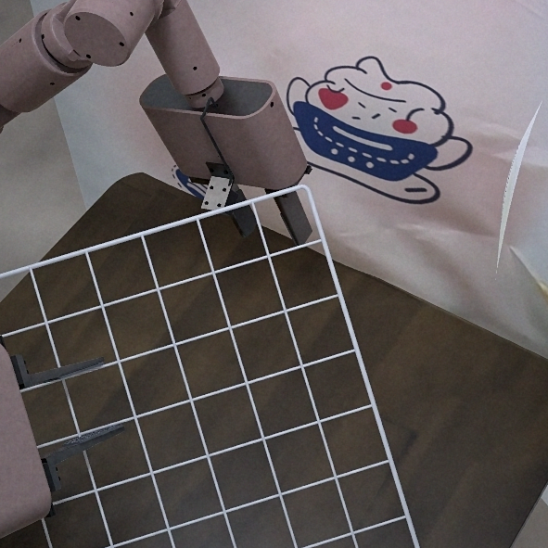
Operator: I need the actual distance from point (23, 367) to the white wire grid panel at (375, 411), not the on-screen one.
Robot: Roughly 30.1 cm
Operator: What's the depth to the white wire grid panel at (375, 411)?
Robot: Roughly 98.6 cm
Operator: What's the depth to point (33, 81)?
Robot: Roughly 102.7 cm
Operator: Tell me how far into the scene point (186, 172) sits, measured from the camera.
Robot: Roughly 114.5 cm
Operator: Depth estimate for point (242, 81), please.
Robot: Roughly 106.1 cm
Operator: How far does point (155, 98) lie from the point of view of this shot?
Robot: Roughly 109.3 cm
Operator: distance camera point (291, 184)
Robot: Roughly 108.3 cm
